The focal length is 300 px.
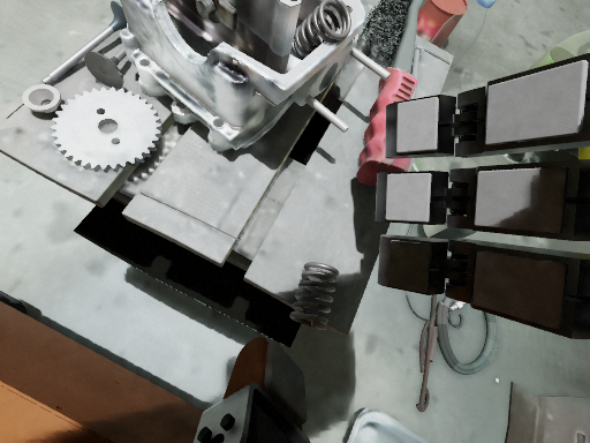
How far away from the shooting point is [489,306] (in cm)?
13.5

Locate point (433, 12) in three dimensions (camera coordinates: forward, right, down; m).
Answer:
(0.742, 0.348, -0.525)

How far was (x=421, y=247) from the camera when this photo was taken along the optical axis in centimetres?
15.6

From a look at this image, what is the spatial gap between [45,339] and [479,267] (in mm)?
348

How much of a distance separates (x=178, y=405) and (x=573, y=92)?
0.355 meters

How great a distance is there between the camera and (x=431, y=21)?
75.9 centimetres

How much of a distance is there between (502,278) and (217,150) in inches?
7.40

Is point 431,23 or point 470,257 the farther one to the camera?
point 431,23

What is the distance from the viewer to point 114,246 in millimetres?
308

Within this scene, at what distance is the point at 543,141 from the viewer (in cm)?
11.9

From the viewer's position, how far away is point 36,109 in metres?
0.192

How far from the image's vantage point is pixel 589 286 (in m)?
0.112

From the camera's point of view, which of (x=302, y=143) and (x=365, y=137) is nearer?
(x=365, y=137)

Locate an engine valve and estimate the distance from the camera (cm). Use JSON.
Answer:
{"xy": [120, 22], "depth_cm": 22.2}

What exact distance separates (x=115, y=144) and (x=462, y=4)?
0.936m

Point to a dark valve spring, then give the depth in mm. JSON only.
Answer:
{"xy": [338, 38], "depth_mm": 172}

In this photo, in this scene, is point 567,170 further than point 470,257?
No

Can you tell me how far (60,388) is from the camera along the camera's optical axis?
0.639ft

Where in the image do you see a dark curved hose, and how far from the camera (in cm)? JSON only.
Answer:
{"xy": [449, 357], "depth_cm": 52.6}

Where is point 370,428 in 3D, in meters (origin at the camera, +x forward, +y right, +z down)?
(0.469, 0.120, 0.328)

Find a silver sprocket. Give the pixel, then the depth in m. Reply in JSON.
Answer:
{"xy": [76, 136], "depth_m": 0.194}
